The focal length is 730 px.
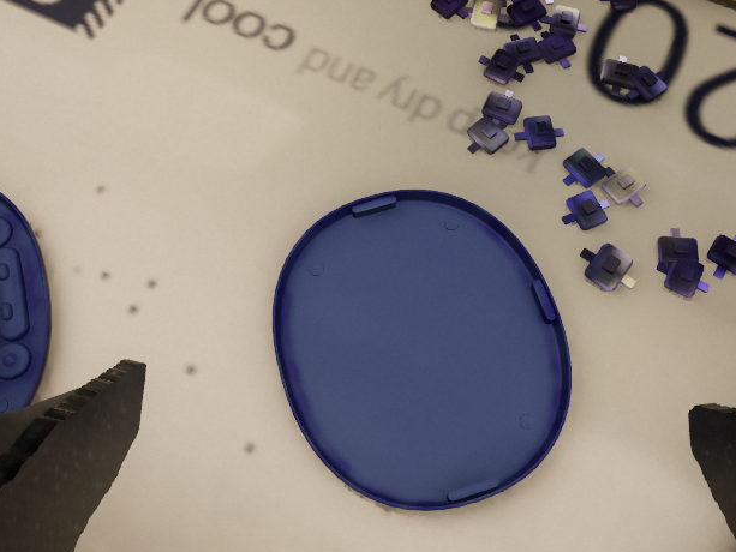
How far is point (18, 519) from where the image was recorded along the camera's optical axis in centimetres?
8.0

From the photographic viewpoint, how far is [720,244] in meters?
0.191

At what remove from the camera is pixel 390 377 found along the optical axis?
18.0cm

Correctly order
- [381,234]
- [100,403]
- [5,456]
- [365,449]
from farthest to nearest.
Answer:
[381,234] > [365,449] > [100,403] > [5,456]

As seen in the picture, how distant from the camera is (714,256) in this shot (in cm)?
19.0

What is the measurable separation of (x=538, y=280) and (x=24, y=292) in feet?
0.427

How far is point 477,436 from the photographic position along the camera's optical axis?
0.174 meters

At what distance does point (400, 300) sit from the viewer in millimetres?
187

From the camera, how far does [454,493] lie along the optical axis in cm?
16.6

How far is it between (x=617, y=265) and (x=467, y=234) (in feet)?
0.129

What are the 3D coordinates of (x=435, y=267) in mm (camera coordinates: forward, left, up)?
(190, -18, 2)

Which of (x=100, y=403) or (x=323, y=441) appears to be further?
(x=323, y=441)

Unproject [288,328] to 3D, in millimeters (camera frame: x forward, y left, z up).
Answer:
(184, 20, -13)

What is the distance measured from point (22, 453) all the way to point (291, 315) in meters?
0.105

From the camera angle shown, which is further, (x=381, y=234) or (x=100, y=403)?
(x=381, y=234)

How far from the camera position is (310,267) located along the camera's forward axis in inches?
7.48

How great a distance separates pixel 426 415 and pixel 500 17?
0.404 ft
